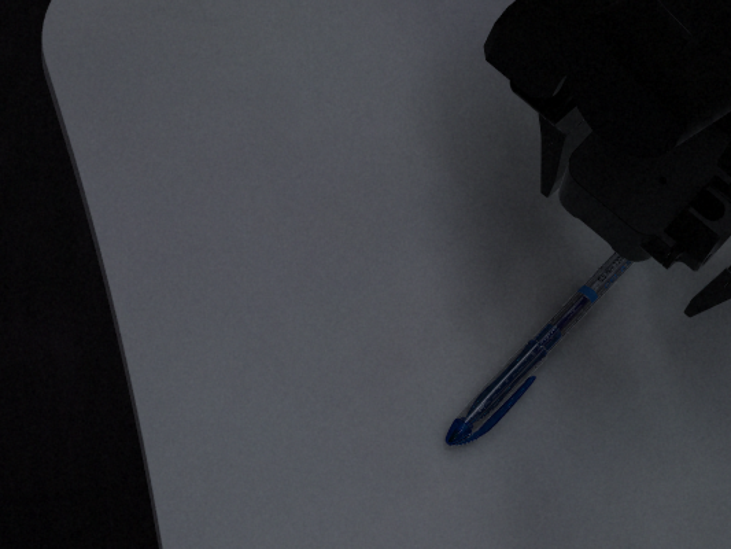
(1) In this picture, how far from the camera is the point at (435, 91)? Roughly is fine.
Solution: ~109 cm
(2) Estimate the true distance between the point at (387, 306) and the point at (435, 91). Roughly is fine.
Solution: ~12 cm
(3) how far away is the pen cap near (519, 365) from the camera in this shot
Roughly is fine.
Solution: ~103 cm
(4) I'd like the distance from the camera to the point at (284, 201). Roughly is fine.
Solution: ~106 cm
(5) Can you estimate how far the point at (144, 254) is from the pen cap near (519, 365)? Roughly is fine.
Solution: ~18 cm
